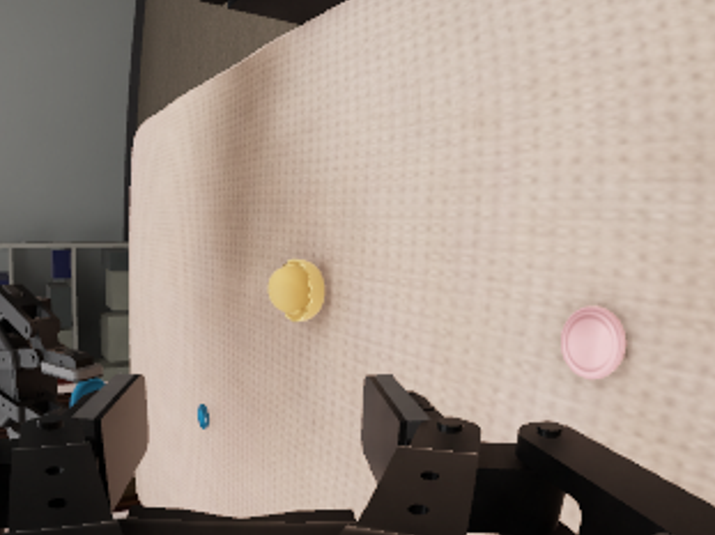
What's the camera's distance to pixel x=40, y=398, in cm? It's 29.3 centimeters away.
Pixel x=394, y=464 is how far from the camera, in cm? Maybe 6.6 centimeters.
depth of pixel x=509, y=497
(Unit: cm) Looks like 8.6 centimeters.
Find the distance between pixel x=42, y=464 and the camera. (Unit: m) Roughly 0.056 meters from the viewpoint.
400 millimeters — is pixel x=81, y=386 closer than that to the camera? Yes.
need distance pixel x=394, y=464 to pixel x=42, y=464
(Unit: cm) Straight line: 4.8 centimeters.
